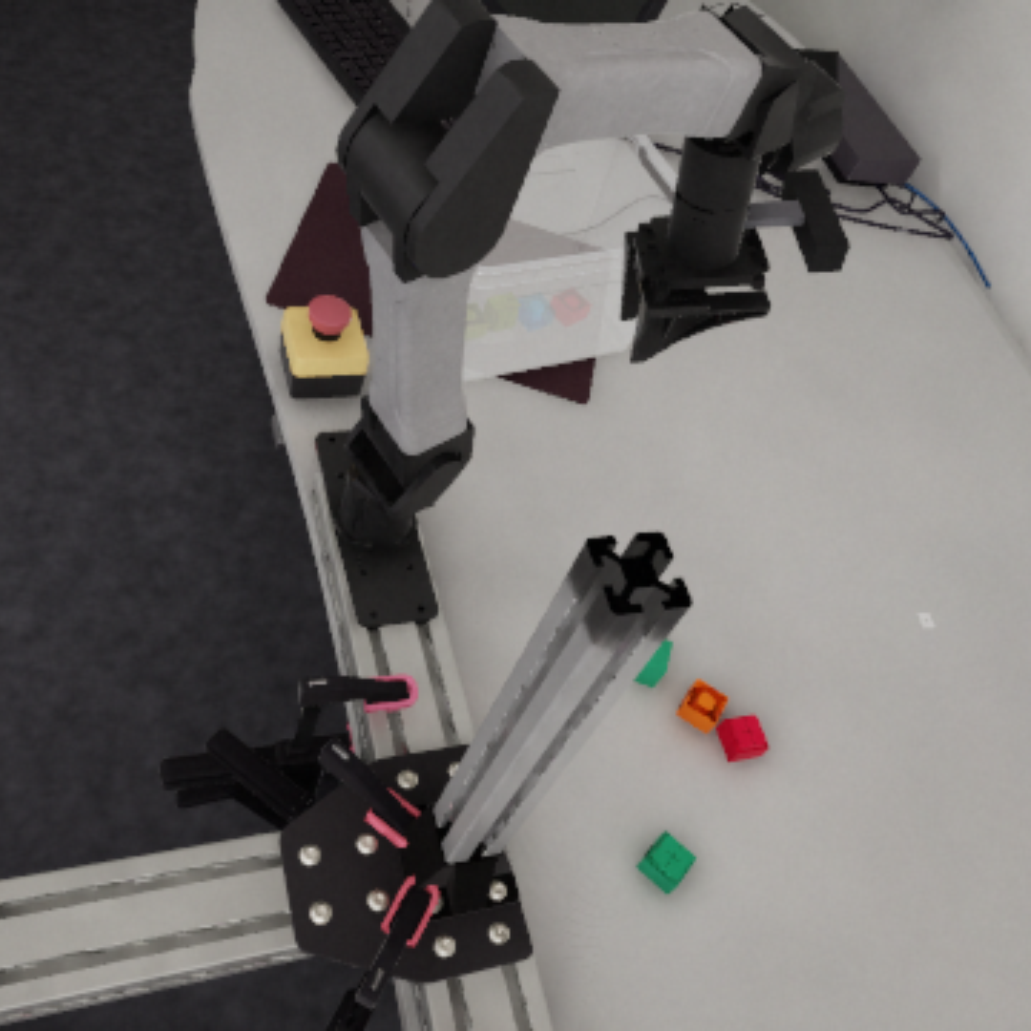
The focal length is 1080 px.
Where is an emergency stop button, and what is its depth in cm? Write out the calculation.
Position in the image: (310, 336)
Edges: (323, 295), (323, 398)
Size in pixels = 398 − 295 = 103 px
Physical size ≈ 9.8 cm
Distance = focal length × physical size / size in pixels = 1080 × 9.8 / 103 = 102.8 cm
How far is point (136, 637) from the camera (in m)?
1.646
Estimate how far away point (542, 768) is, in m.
0.608
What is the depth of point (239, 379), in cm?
199.0
